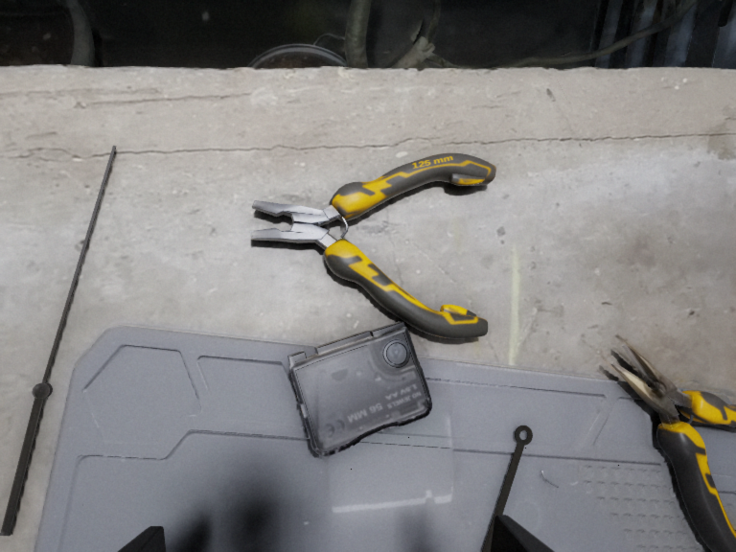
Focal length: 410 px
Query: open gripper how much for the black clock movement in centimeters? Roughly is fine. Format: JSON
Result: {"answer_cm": 6}
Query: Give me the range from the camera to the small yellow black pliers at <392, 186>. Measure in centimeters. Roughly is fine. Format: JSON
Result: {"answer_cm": 20}
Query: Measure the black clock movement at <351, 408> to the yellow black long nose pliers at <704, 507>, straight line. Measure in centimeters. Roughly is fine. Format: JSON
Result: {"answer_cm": 19}
